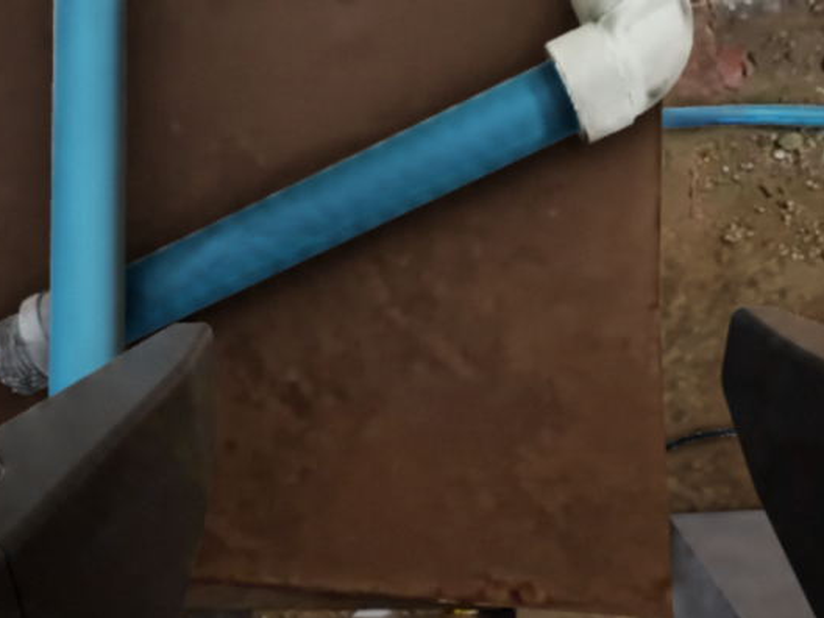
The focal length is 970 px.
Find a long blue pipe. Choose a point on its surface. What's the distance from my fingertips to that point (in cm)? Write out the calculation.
Where the fingertips would meet: pixel (471, 359), depth ≈ 11.2 cm
Long blue pipe: pixel (97, 130), depth ≈ 27.5 cm
Ahead = object depth − fingertip depth = 27.5 − 11.2 = 16.3 cm
Right of the fingertips ≈ -9.4 cm
Down from the fingertips ≈ -6.7 cm
Total distance = √(ahead² + right² + down²) = √(16.3² + (-9.4)² + (-6.7)²) = 20.0 cm
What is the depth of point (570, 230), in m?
0.290
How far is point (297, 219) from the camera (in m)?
0.278
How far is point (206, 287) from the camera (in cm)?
28.6
